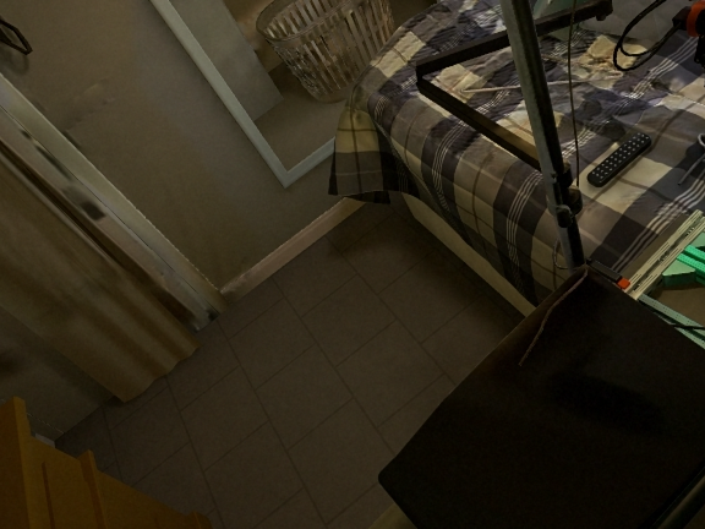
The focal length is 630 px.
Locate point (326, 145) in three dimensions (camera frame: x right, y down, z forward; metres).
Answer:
(-0.106, -0.486, 2.567)

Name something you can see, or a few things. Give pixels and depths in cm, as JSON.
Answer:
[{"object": "laundry basket", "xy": [345, 52], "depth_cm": 256.0}, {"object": "black remote", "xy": [635, 148], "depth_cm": 136.3}]

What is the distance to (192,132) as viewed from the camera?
90.37 inches

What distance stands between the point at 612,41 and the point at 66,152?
171.1 centimetres

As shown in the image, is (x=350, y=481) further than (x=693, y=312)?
Yes

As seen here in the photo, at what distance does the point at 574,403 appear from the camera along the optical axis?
0.826 m

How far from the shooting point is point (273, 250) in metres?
2.741

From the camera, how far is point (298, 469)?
2129 mm

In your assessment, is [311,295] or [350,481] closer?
[350,481]

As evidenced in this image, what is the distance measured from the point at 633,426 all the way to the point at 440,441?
26.5cm

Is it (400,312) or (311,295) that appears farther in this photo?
(311,295)

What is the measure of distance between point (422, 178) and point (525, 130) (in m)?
0.364

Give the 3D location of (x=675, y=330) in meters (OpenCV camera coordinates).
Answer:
(0.440, 0.090, 0.830)

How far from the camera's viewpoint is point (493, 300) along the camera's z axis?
2208 millimetres

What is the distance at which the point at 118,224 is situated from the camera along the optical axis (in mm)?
2332

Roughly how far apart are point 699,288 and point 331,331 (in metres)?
1.558

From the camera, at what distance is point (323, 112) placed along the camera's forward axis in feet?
8.931

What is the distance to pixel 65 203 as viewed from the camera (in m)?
2.205
